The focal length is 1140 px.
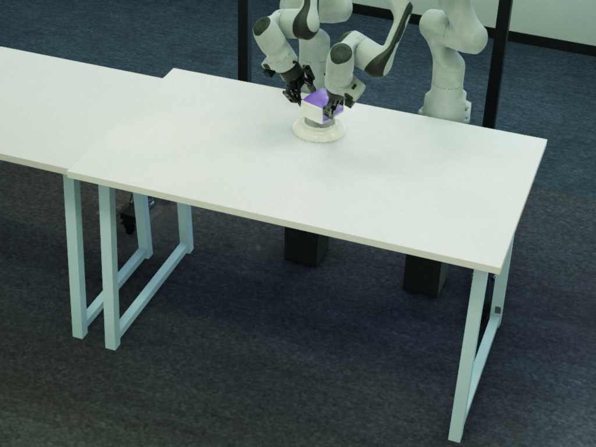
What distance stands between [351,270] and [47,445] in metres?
1.437

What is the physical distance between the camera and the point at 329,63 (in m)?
3.545

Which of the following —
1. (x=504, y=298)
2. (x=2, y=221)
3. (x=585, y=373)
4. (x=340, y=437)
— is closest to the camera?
(x=340, y=437)

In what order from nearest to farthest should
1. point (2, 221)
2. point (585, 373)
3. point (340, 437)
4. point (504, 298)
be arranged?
point (340, 437)
point (585, 373)
point (504, 298)
point (2, 221)

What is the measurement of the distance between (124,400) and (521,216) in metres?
1.970

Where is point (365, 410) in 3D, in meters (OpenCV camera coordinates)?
(0.229, 0.636, 3.880)

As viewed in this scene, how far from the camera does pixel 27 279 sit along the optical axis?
443.7 cm

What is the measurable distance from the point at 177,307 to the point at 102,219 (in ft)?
2.032

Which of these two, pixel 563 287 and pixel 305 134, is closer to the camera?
pixel 305 134

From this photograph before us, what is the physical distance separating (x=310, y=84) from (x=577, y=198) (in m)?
1.716

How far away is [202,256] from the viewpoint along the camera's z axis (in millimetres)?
4595

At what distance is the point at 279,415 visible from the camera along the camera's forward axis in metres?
3.844

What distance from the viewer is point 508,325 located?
4.282 meters

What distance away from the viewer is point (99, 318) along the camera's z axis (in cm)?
425.2

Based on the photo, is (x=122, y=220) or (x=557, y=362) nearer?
(x=557, y=362)

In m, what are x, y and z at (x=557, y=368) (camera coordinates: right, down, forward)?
(0.933, 0.521, 4.085)

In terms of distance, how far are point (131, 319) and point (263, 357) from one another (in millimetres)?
517

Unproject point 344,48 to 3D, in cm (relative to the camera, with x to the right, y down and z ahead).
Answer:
(14.5, -54.3, 353.1)

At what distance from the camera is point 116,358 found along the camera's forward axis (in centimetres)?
406.6

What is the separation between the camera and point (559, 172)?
5.223 metres

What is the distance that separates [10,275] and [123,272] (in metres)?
0.455

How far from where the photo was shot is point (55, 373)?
3988 millimetres

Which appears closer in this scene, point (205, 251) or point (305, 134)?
point (305, 134)
